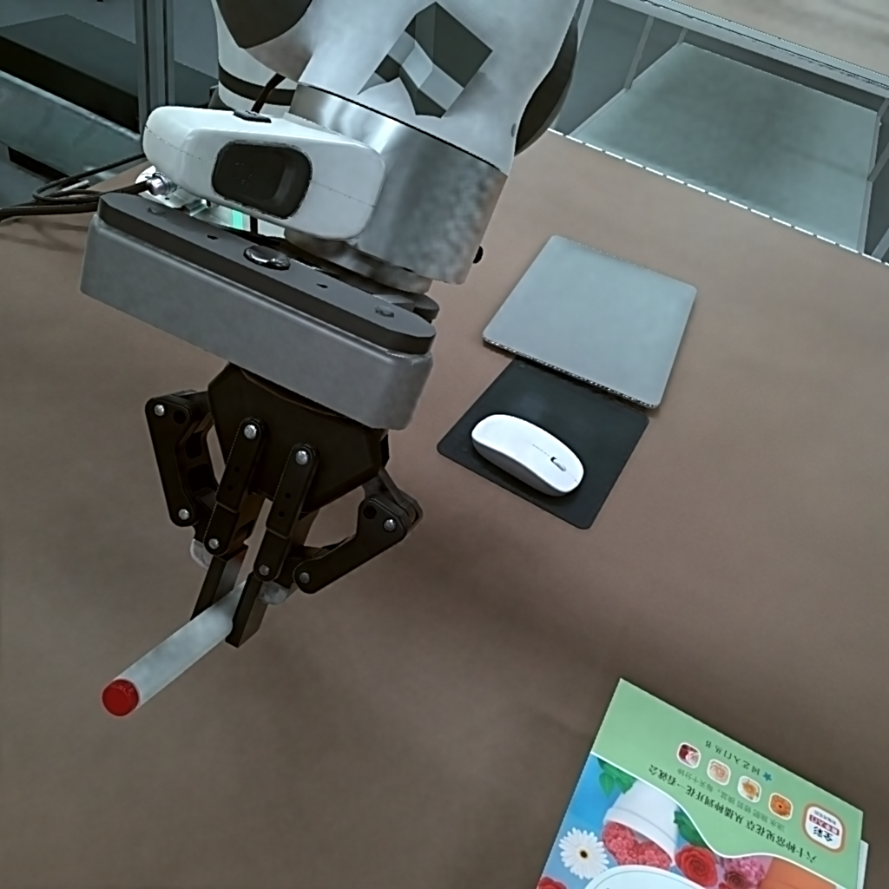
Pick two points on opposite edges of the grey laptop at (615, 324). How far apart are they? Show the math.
True span ≈ 21.0 cm
Edge pixels: (516, 285), (677, 349)
Apparent span = √((677 - 516)² + (349 - 285)²) = 173 px
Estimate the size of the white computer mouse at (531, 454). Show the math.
True span ≈ 11.2 cm
Edge pixels: (479, 423), (579, 483)
Apparent span = √((579 - 479)² + (483 - 423)²) = 117 px
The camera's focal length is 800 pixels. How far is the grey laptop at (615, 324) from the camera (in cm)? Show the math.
Depth = focal length · true span / apparent span = 800 · 21.0 / 173 = 97.1 cm
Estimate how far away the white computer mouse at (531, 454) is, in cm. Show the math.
Depth = focal length · true span / apparent span = 800 · 11.2 / 117 = 76.6 cm
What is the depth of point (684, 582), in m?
0.708
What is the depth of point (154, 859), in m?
0.463
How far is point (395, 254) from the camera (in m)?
0.287
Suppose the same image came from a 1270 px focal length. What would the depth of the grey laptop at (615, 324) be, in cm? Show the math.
Depth = focal length · true span / apparent span = 1270 · 21.0 / 173 = 154.2 cm
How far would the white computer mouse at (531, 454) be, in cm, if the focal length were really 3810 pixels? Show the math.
Depth = focal length · true span / apparent span = 3810 · 11.2 / 117 = 364.7 cm
